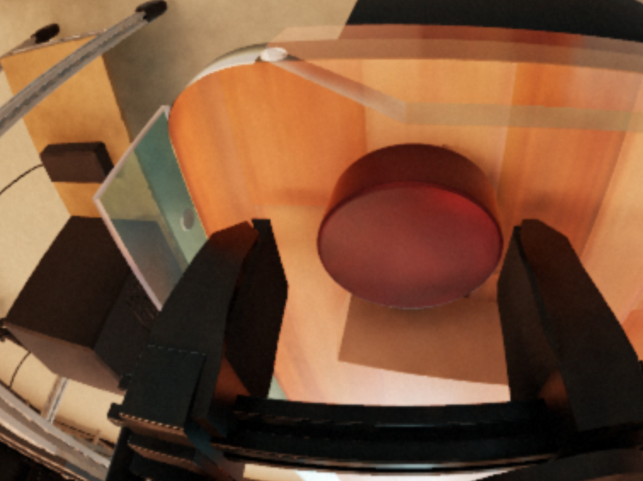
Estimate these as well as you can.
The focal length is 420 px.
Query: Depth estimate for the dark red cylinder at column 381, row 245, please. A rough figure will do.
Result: 9 centimeters.
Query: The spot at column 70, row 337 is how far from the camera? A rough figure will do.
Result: 54 centimeters.
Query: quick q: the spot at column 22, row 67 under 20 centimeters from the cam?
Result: No.
